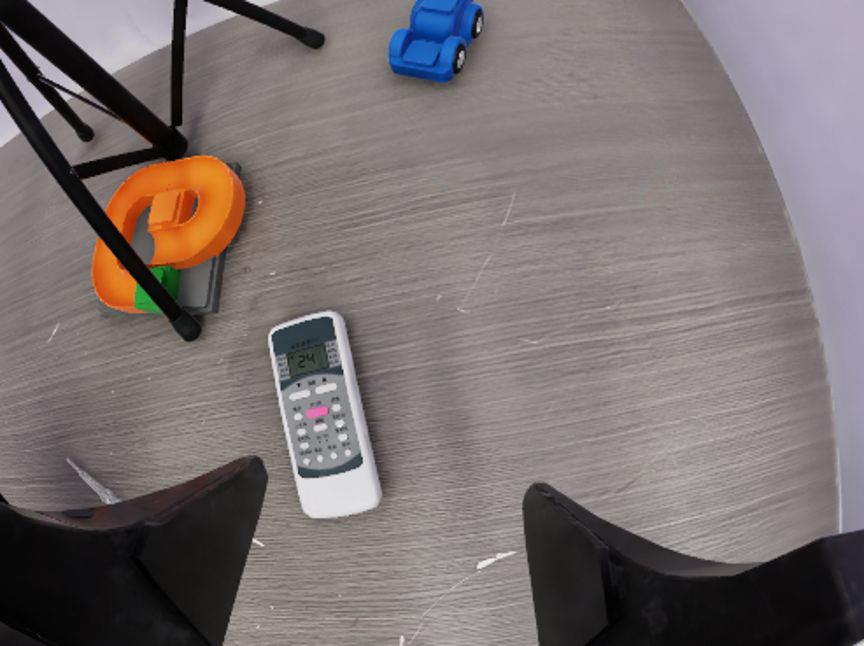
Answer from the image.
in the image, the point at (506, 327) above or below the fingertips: Above.
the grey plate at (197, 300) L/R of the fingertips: Left.
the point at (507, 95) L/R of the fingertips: Right.
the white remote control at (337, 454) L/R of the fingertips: Left.
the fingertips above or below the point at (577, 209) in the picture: Below.
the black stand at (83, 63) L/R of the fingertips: Left.
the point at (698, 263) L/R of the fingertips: Right.
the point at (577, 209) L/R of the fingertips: Right.
